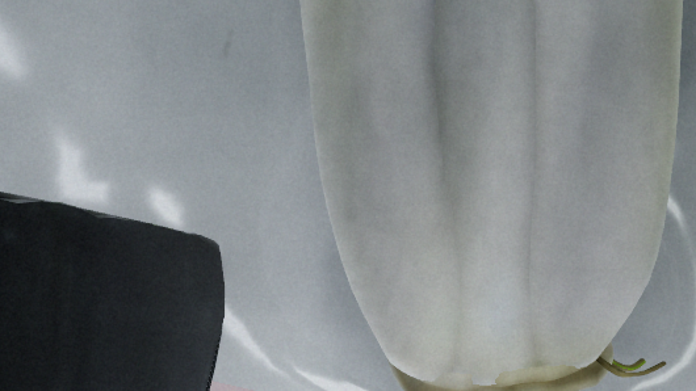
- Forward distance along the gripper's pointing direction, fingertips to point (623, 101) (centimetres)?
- roughly 0.8cm
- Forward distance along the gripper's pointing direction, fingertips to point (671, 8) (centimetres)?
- roughly 1.4cm
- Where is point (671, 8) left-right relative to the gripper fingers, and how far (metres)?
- right 0.021m
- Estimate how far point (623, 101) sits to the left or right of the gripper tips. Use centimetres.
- right 1.5cm
